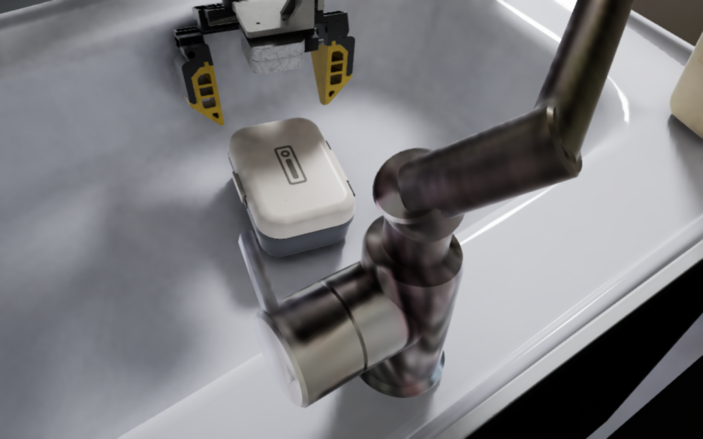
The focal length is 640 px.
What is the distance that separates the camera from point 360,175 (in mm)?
620

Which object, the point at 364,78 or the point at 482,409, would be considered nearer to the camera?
the point at 482,409

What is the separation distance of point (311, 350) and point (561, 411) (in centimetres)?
67.8

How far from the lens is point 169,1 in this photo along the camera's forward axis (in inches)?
22.44

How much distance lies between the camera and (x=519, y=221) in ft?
1.398

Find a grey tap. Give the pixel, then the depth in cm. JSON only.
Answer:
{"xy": [393, 292], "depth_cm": 28.4}

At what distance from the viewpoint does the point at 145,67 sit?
0.559 metres

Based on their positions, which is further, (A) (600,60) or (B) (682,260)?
(B) (682,260)

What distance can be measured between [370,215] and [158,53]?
0.775ft

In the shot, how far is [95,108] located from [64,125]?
0.028 m

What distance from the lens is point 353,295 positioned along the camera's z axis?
285mm

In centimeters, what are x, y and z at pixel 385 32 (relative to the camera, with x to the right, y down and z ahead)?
(3.6, -19.9, 68.0)

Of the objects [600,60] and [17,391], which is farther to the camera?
[17,391]

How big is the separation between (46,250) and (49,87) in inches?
5.28

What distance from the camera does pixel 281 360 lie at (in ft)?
0.916

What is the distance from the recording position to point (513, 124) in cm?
22.9

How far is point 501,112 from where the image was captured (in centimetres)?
61.4

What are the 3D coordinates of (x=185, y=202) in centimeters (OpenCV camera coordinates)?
(-15.1, -1.5, 58.0)
